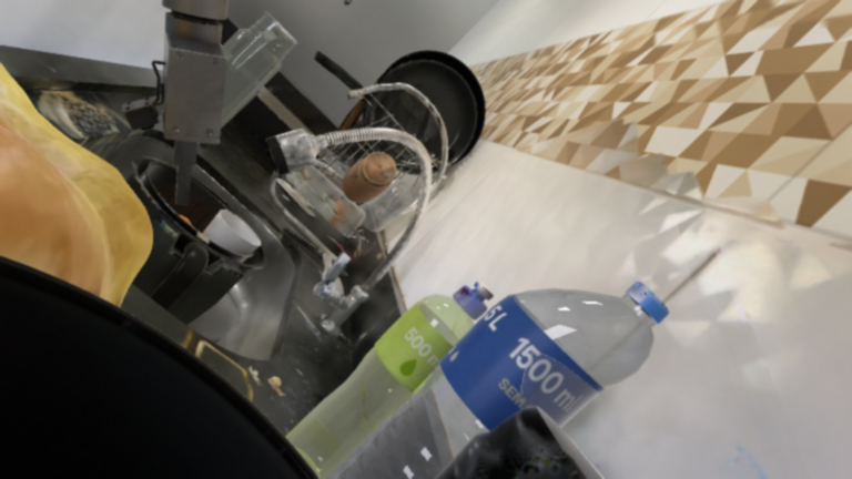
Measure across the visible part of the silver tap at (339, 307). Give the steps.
Physical size ≈ 7.8 cm
Endpoints: (324, 327), (356, 285)
Size in pixels = √((356 - 324)² + (327 - 285)²) = 53 px
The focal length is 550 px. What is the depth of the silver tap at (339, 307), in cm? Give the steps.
Distance = focal length × physical size / size in pixels = 550 × 7.8 / 53 = 80.9 cm
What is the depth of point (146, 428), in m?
0.197
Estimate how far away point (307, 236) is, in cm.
115.6
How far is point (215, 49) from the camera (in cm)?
46.1
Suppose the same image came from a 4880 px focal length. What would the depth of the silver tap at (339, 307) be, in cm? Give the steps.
Distance = focal length × physical size / size in pixels = 4880 × 7.8 / 53 = 718.2 cm
